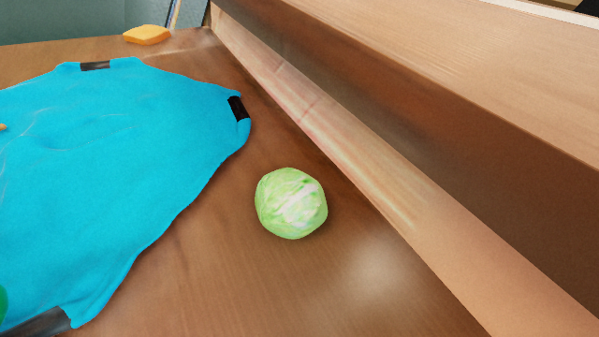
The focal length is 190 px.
From the viewpoint of this photo, point 15,293 is 11.3 centimeters away.
From the viewpoint of this photo, point 467,45 is 7.2 centimeters away.
The direct distance between the green cabbage toy at 289,188 and the orange bread slice toy at 150,35 works out to 40.4 centimeters.
In camera coordinates, the green cabbage toy at 289,188 has a depth of 14.0 centimeters.
Point 84,86 is at a depth of 24.0 centimeters.
The distance separating point 480,51 and point 16,193 is roughly 29.6 centimeters.
Measured point to point, point 15,293 and point 84,86 are 24.2 centimeters apart.
The distance from the camera to the orange bread slice toy at 150,35 is 33.1 centimeters.
